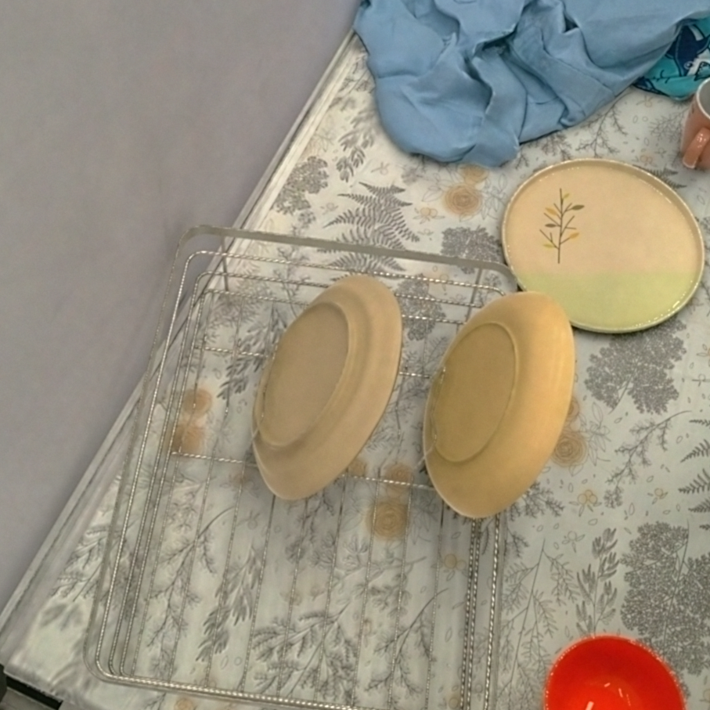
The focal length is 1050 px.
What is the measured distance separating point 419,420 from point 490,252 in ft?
0.671

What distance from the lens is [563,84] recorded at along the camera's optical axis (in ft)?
3.716

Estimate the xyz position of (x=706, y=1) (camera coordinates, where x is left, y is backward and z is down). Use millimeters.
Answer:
(-379, -1119, -380)

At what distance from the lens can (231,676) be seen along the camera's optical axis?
0.892m

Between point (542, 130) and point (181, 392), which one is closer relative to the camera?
point (181, 392)

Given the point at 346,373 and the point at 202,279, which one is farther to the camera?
the point at 202,279

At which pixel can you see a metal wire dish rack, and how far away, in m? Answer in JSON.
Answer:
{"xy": [339, 246], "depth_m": 0.954}

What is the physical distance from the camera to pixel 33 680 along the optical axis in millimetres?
884

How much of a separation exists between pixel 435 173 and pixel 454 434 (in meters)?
0.352

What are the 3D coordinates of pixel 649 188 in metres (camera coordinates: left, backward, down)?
(-0.315, -1.121, -0.179)

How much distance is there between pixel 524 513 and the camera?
0.964 meters

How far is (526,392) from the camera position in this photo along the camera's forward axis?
0.821 metres

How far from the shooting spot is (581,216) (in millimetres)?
1102

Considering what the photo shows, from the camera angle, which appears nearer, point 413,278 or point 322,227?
point 413,278

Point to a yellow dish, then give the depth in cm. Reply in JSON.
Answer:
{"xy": [484, 455], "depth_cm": 84.3}

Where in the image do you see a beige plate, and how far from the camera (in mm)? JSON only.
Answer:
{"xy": [582, 246], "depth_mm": 1085}

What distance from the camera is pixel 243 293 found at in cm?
102.0

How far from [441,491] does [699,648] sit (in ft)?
0.859

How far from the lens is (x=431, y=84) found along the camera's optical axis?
1.118 m

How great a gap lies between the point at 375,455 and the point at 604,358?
250mm
